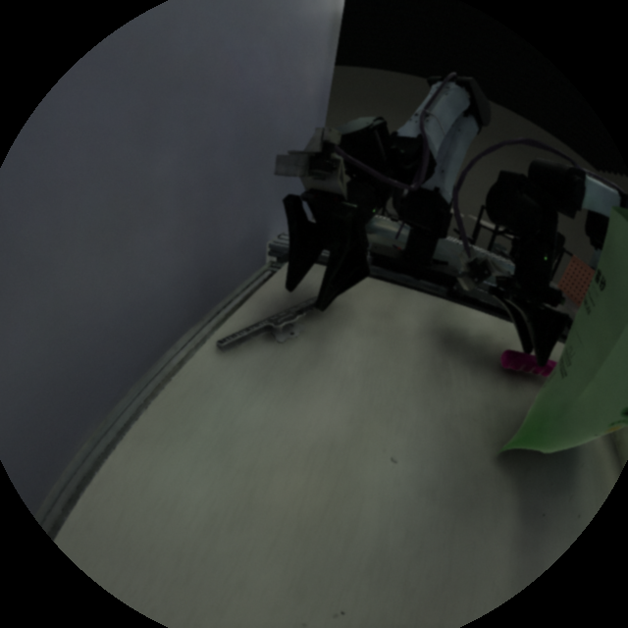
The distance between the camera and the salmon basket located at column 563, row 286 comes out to 25.8 inches.
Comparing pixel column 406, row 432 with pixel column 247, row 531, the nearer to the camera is pixel column 247, row 531.
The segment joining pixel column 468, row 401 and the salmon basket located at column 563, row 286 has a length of 43.1 inches.
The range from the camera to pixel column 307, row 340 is 10.4 inches.
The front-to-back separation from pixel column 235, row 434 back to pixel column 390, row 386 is 2.3 inches.
